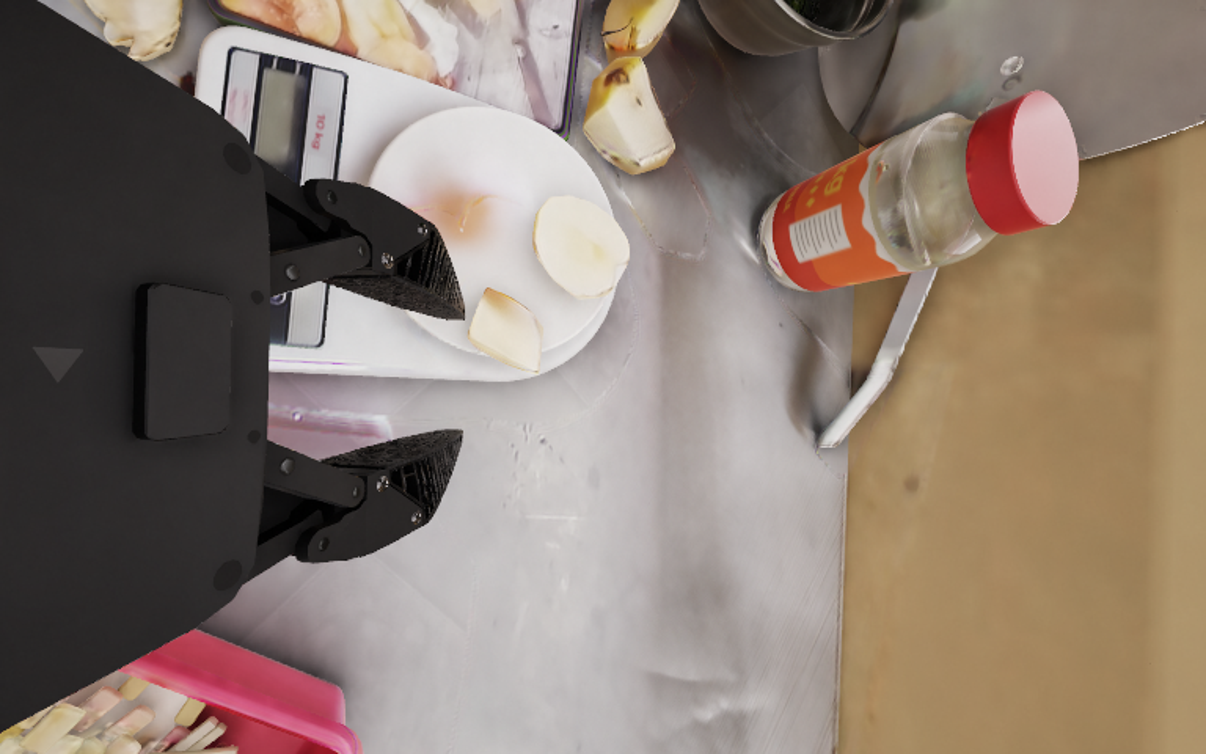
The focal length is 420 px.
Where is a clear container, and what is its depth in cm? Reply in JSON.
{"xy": [880, 230], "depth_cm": 27.8}
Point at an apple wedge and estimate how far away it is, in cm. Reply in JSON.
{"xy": [497, 327], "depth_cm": 23.6}
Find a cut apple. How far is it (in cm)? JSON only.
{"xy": [567, 252], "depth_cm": 24.3}
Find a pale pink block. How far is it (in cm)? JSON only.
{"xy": [99, 706], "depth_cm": 19.8}
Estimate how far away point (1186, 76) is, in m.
0.24
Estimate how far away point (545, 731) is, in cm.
30.4
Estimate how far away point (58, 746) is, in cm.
18.8
